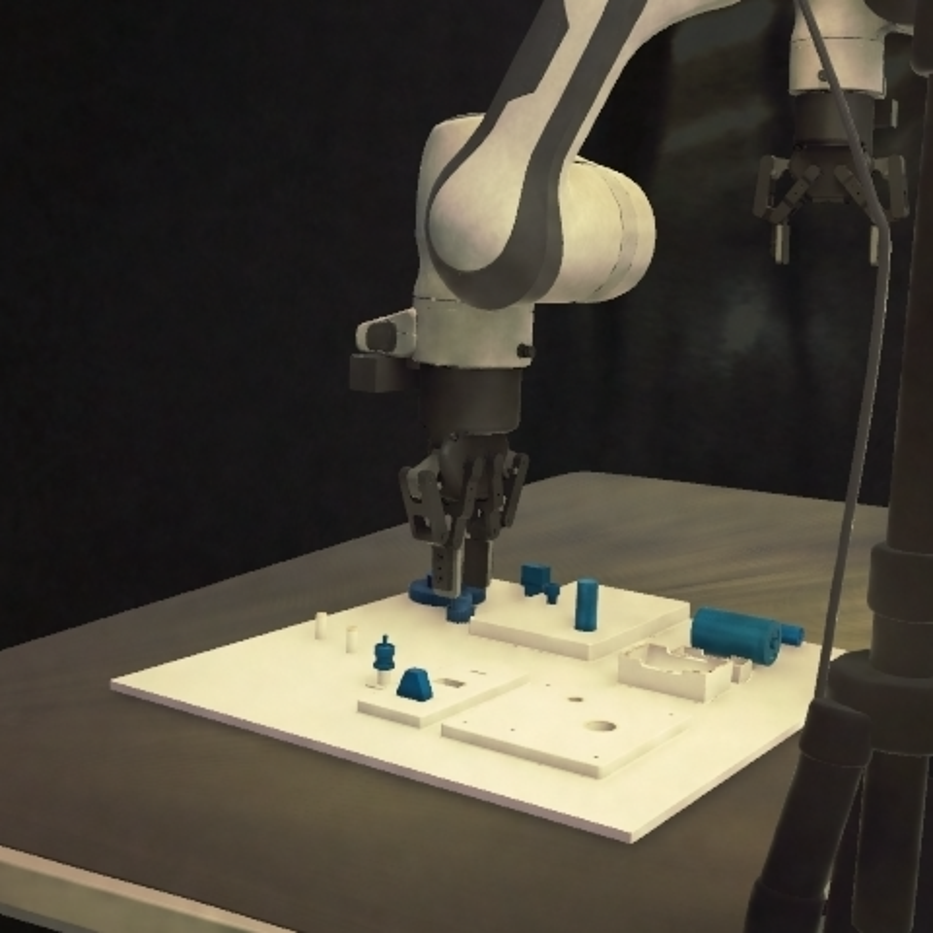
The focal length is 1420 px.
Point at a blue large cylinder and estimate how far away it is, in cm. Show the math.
Pixel: (739, 638)
Edges: (692, 627), (781, 645)
Apparent span = √((781 - 692)² + (645 - 627)²) = 91 px
Real span ≈ 6.5 cm
Distance = focal length · real span / apparent span = 1420 · 6.5 / 91 = 101.4 cm
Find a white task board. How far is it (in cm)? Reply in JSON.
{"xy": [549, 716], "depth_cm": 85.2}
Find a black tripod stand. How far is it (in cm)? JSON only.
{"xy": [875, 757], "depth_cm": 51.7}
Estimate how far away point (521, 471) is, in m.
1.11
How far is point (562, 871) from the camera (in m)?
0.68
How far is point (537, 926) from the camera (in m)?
0.63
